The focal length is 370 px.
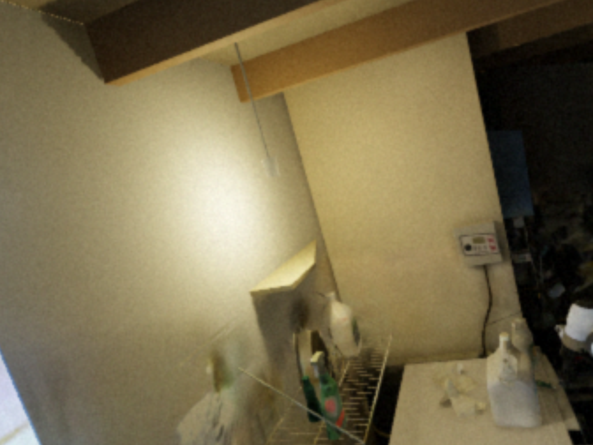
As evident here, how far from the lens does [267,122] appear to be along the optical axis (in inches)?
66.15

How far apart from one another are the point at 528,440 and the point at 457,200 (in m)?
0.99

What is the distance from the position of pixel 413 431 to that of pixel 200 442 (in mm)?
841

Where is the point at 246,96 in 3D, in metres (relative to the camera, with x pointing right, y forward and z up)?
(-0.163, 1.494, 0.502)

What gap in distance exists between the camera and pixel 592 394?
5.948ft

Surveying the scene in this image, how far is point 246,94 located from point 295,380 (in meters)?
1.14

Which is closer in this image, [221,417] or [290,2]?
[290,2]

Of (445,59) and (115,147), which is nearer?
(115,147)

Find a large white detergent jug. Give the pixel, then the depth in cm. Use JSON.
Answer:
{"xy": [514, 398], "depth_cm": 121.7}

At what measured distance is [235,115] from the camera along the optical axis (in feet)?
4.80

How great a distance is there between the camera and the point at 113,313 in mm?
895

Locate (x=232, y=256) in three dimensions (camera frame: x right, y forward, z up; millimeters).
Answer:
(-181, 1284, -109)

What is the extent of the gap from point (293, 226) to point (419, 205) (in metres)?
0.62

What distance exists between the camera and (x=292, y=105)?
188.8 cm

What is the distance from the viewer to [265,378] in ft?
4.33

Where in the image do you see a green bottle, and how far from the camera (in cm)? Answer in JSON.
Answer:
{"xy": [330, 392], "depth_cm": 115.8}

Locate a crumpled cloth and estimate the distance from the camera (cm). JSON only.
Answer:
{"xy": [465, 403], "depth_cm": 138.1}

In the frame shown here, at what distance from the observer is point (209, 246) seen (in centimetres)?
119.7

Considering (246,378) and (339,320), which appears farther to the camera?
(339,320)

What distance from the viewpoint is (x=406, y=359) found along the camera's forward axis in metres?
1.95
